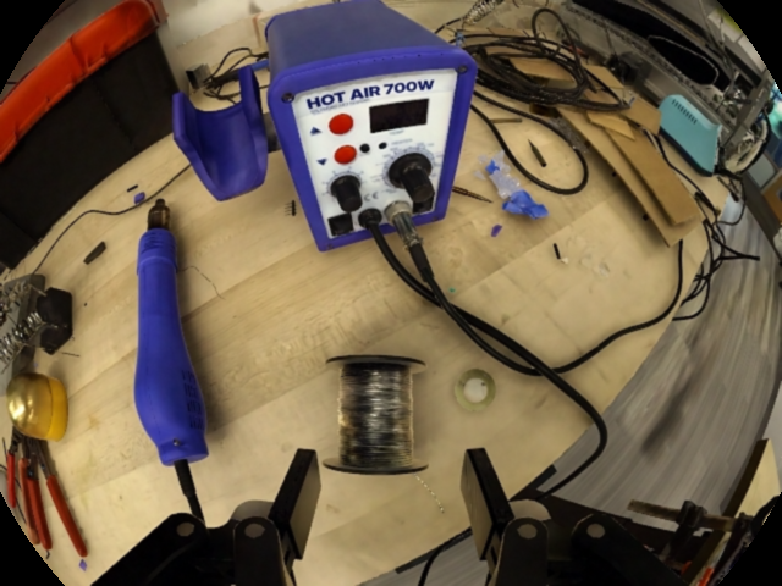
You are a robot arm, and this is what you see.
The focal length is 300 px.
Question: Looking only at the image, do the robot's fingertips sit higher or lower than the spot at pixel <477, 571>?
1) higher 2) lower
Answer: 1) higher

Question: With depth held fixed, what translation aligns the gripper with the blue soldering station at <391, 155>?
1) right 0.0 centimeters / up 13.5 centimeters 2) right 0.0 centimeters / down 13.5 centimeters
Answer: 1) right 0.0 centimeters / up 13.5 centimeters

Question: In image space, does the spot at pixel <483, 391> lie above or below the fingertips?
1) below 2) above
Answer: 2) above

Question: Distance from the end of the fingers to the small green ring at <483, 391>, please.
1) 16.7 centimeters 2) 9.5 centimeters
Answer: 2) 9.5 centimeters

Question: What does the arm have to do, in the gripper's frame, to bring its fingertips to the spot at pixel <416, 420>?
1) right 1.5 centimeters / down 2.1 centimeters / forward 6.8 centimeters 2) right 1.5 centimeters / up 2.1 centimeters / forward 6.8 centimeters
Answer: 1) right 1.5 centimeters / down 2.1 centimeters / forward 6.8 centimeters

